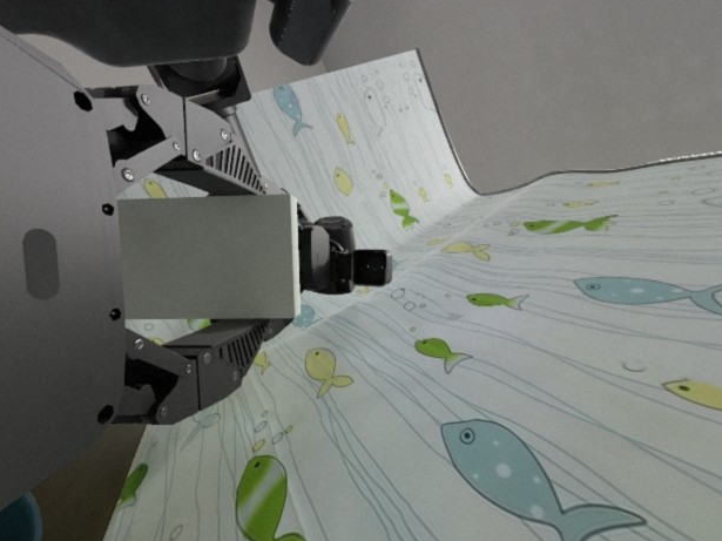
Prompt: Tell me the distance between the camera and the spot at [218, 413].
(A) 2.29 metres
(B) 1.41 metres
(C) 0.87 metres
(D) 0.54 metres
Response: D

Prompt: What distance separates the spot at [548, 345] from the camera?
(A) 0.16 metres
(B) 0.68 metres
(C) 0.33 metres
(D) 1.42 metres
Response: C

Prompt: Depth check: which is nearer the camera, the spot at [326, 181] or the spot at [640, 208]?
(A) the spot at [640, 208]
(B) the spot at [326, 181]
Response: A

Prompt: Checking: how far is the spot at [488, 448] from my camera right now?
(A) 0.15 metres
(B) 0.26 metres
Response: B

Prompt: How far is the spot at [488, 448] away from the spot at [326, 181]?
(A) 0.78 metres
(B) 0.20 metres
(C) 0.32 metres
(D) 0.50 metres
Response: A

Prompt: between the spot at [392, 384] and the spot at [553, 275] which is further from camera
(A) the spot at [553, 275]
(B) the spot at [392, 384]
Response: A

Prompt: Quick check: how far is the spot at [218, 413] from the spot at [392, 384]?
(A) 0.55 metres
(B) 0.25 metres
(C) 0.37 metres
(D) 0.17 metres
Response: C

